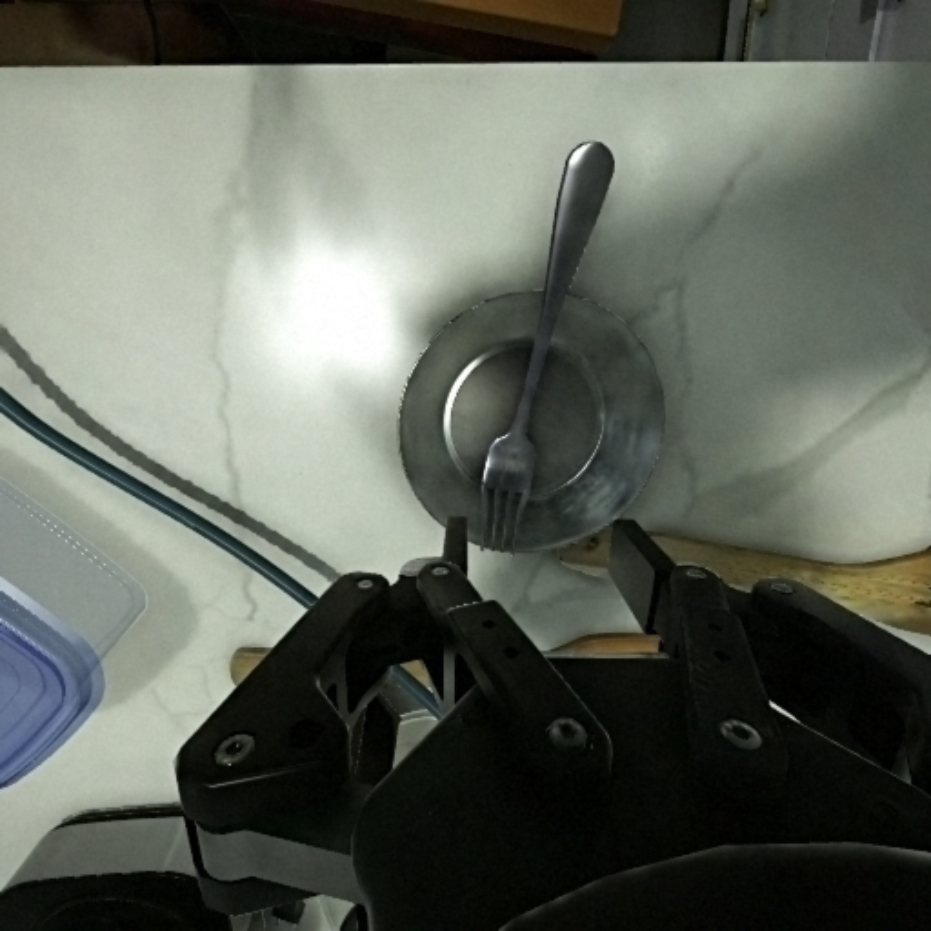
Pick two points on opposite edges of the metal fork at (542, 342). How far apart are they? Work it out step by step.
Physical span ≈ 18.3 cm
Edges: (491, 540), (595, 141)
Apparent span = √((595 - 491)² + (540 - 141)²) = 412 px
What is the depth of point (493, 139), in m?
0.22
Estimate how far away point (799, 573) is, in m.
0.29
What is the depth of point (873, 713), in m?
0.10
